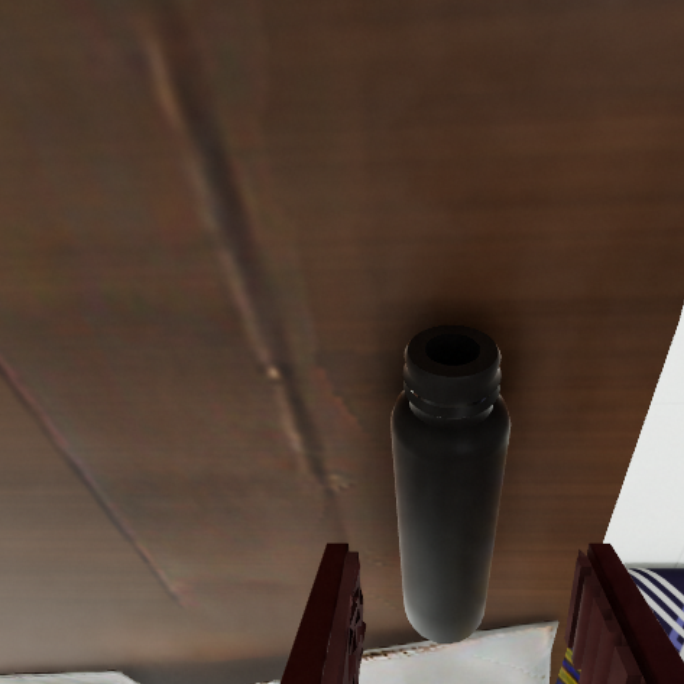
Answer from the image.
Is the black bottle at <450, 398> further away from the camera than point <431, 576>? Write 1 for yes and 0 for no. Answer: 0
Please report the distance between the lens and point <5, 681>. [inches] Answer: 9 in
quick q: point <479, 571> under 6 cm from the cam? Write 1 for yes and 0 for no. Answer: 0
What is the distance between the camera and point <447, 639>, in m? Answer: 0.11 m
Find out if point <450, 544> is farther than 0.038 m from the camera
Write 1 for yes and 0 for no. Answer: 1
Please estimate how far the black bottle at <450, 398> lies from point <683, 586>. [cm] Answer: 95 cm
